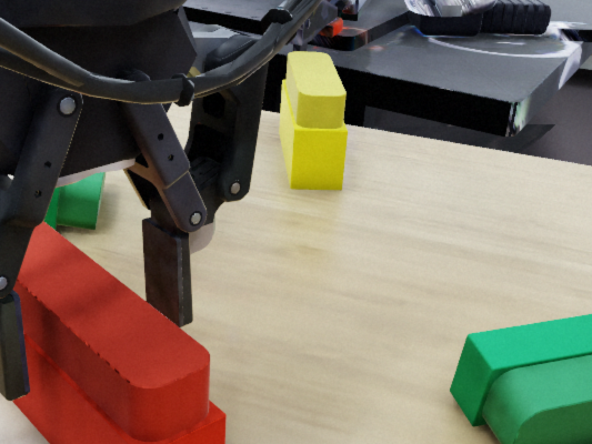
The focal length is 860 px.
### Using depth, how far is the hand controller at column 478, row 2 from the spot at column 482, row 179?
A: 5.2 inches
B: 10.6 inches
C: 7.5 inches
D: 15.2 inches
B

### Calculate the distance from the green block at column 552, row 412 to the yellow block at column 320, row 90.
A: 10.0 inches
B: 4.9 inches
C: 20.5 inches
A

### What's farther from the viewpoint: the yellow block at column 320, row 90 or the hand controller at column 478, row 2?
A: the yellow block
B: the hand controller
B

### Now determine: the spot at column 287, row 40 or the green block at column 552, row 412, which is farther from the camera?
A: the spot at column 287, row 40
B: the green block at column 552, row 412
B

